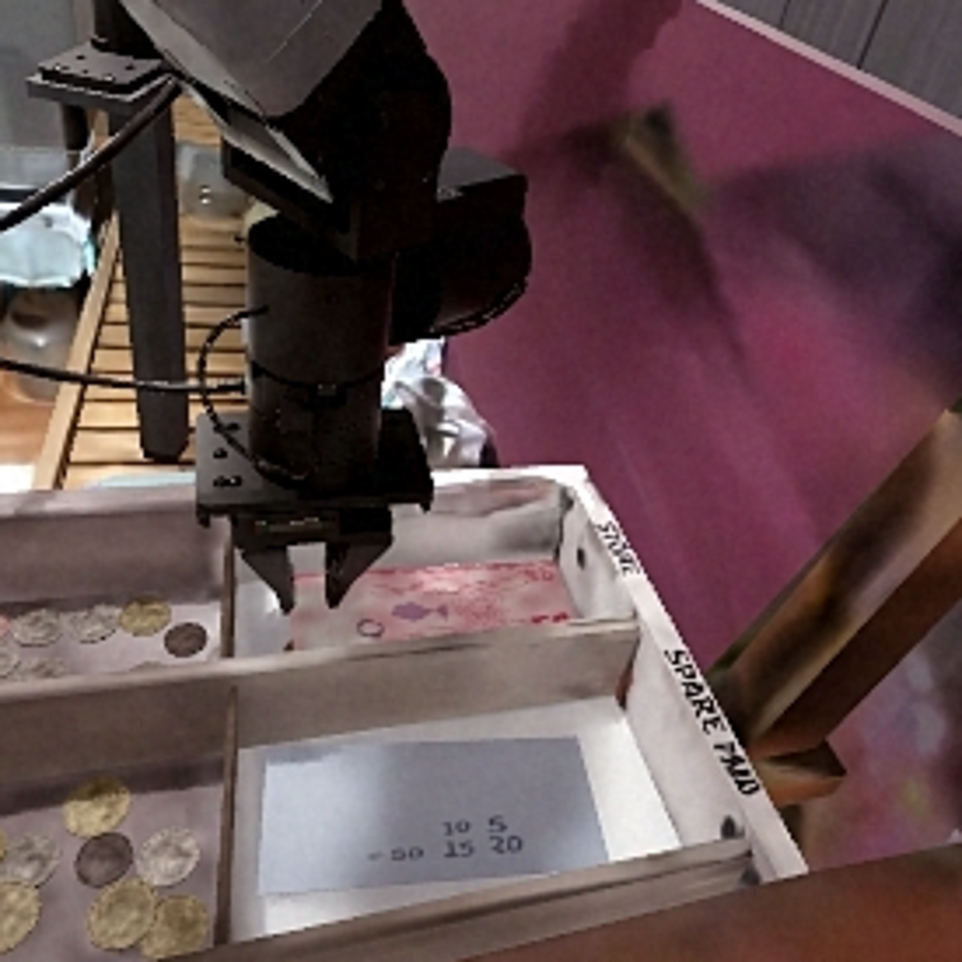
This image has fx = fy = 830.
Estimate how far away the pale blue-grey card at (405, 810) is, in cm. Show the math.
Physical size ≈ 14.7 cm
Opposite edges: (263, 822), (594, 796)
Size in the image = √((594 - 263)² + (822 - 796)²) = 332 px
Depth = focal length · physical size / size in the image = 830 · 14.7 / 332 = 36.8 cm
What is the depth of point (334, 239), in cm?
28.6
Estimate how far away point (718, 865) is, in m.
0.319
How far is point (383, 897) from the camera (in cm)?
33.6
